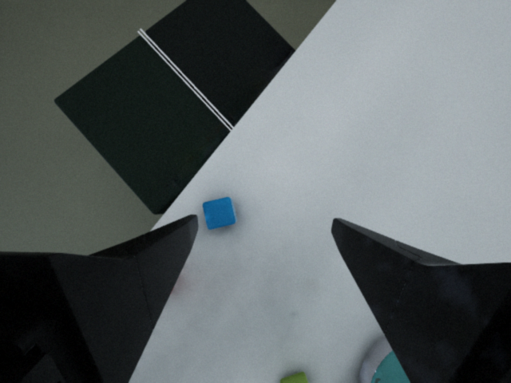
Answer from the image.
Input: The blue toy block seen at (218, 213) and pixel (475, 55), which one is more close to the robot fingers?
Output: blue toy block seen at (218, 213)
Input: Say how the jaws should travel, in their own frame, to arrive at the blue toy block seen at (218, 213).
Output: left by 4.0 cm, down by 1.4 cm, forward by 4.4 cm
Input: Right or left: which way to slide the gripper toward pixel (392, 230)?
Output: right
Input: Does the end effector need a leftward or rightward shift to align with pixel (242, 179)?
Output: left
